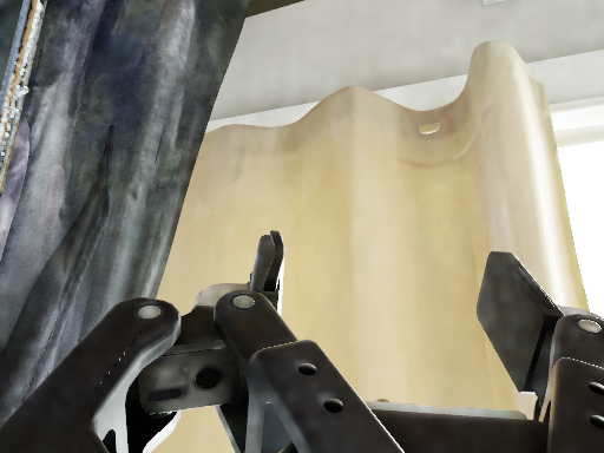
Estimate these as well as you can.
> How far back from the lens is the point at (159, 107)?
About 860mm
> Tell me if the point at (579, 60) is beyond 2000mm from the camera. Answer yes or no.
No
> how far away is the point at (48, 444) from the camera in this shot
About 80mm
